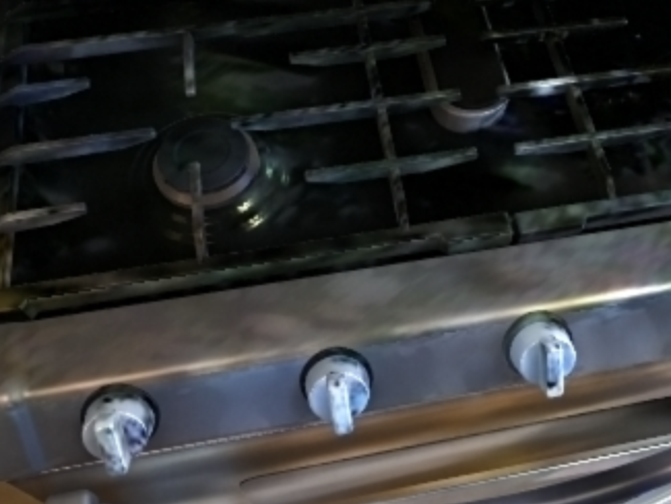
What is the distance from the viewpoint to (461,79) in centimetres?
64.7

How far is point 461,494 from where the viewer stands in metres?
0.855

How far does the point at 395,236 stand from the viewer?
549mm

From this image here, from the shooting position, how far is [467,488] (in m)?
0.834

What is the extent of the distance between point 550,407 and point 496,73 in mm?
282

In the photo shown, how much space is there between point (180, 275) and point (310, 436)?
0.154m

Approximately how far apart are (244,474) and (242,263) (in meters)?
0.198

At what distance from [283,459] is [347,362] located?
15.2 cm

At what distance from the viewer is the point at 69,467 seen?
57.0cm

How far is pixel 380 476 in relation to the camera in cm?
72.1

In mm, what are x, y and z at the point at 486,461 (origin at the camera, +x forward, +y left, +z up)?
(741, -144, -200)

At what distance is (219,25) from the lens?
64.7cm

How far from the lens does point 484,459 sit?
2.405 feet

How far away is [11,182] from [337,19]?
0.279 m

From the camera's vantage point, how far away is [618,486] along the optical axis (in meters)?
0.564

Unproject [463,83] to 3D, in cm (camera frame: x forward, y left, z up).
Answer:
(64.5, -10.7, 14.0)

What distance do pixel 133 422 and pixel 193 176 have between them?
0.571 ft

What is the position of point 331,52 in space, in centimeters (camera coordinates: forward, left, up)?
(62.5, 0.2, 15.8)
